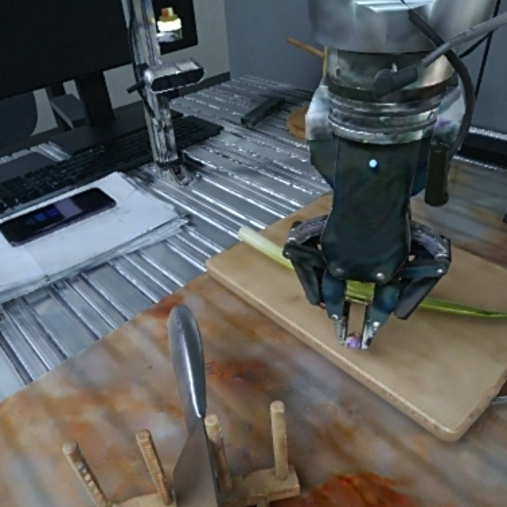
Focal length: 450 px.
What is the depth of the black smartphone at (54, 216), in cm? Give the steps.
Physical size: about 16.4 cm
Endpoints: (4, 236), (108, 195)
Size in pixels = sqrt((108 - 4)^2 + (236 - 195)^2) = 112 px
Distance from the camera = focal length * physical size / size in pixels = 450 * 16.4 / 112 = 65.9 cm
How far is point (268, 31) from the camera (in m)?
1.124
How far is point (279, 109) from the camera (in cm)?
100.1
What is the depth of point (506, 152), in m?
0.715
